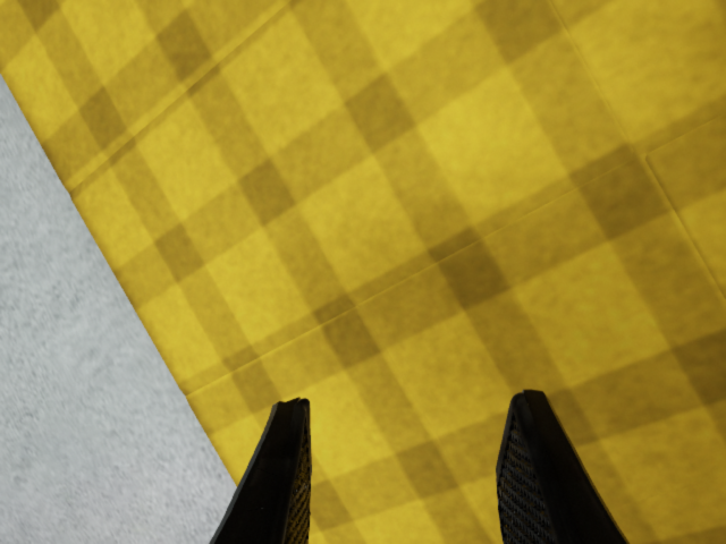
forward distance from the gripper tips along the tool axis to the point at [469, 472] - 45 millimeters.
end effector tip to the point at [469, 177] distance - 76 millimeters.
the point at [469, 472] horizontal offset from tool tip - Right by 21 millimeters.
